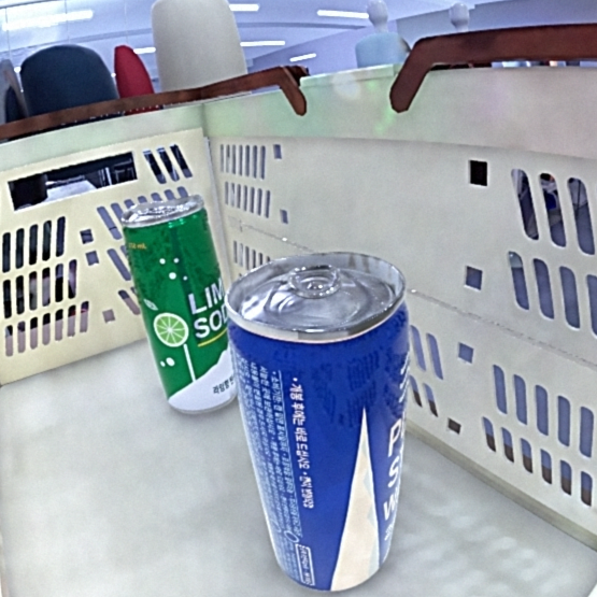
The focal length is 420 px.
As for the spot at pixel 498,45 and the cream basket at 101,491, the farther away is the cream basket at 101,491.
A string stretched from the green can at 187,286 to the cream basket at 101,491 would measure one hundred twenty-nine millimetres.
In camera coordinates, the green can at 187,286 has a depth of two hundred twenty-four millimetres.
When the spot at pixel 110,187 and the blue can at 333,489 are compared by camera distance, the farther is the spot at pixel 110,187.
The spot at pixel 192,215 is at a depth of two hundred sixteen millimetres.
